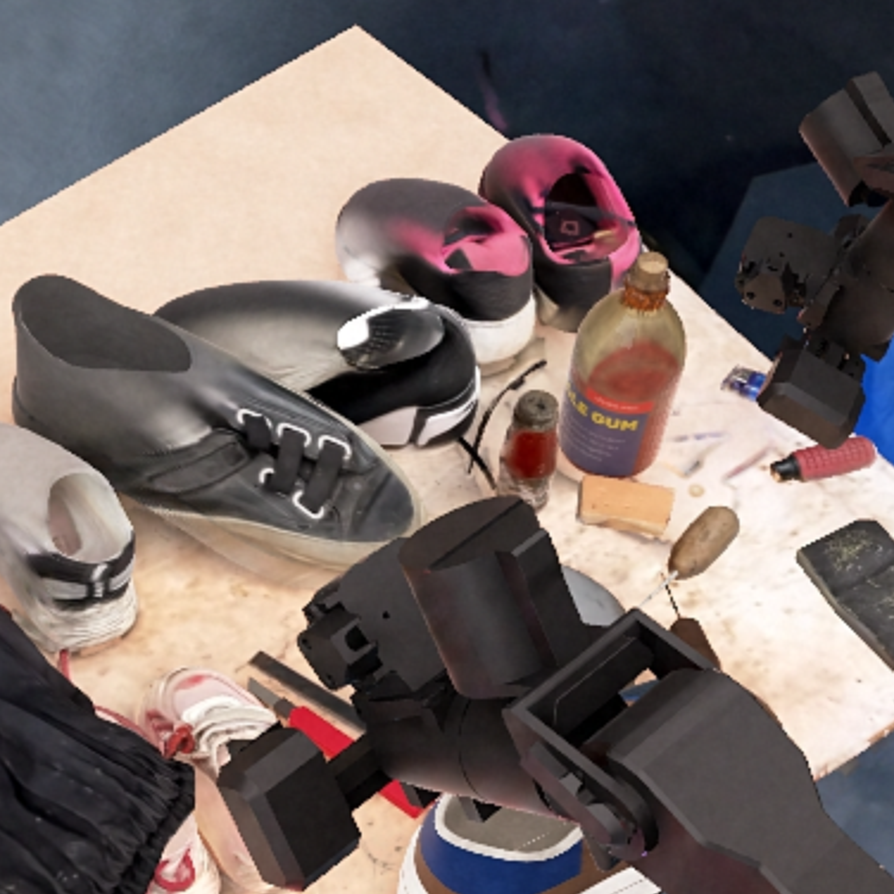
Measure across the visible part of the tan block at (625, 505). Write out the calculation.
Physical size ~ 6.2 cm
Edges: (578, 498), (670, 512)
Size in the image = sqrt((670 - 578)**2 + (512 - 498)**2) = 93 px
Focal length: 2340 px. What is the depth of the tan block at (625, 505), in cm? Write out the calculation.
Depth = focal length * physical size / size in the image = 2340 * 6.2 / 93 = 156.0 cm
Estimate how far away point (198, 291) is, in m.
1.62
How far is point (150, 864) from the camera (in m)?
1.29
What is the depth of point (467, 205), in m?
1.62
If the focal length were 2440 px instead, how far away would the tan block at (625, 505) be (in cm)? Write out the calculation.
Depth = focal length * physical size / size in the image = 2440 * 6.2 / 93 = 162.7 cm
